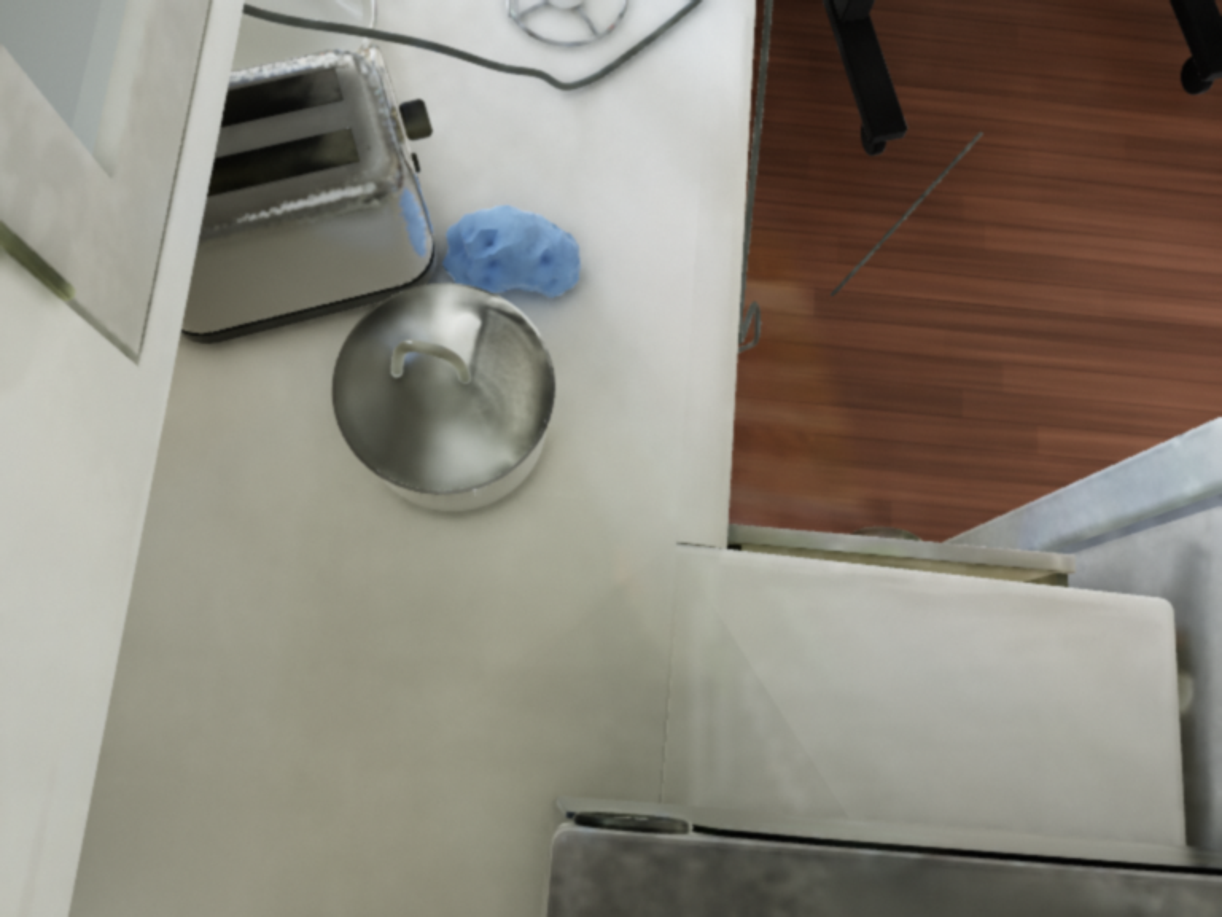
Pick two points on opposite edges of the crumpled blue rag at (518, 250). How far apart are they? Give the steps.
True size: about 11.9 cm
Opposite edges: (447, 244), (578, 255)
Size in pixels = sqrt((578 - 447)^2 + (255 - 244)^2) = 131 px
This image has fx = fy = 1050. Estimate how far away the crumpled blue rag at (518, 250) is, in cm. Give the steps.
Depth = focal length * true size / size in pixels = 1050 * 11.9 / 131 = 95.4 cm
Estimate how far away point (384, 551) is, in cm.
91.0
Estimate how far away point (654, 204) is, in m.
1.006
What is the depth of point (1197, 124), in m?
2.121
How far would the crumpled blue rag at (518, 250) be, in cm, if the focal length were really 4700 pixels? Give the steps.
Depth = focal length * true size / size in pixels = 4700 * 11.9 / 131 = 426.9 cm
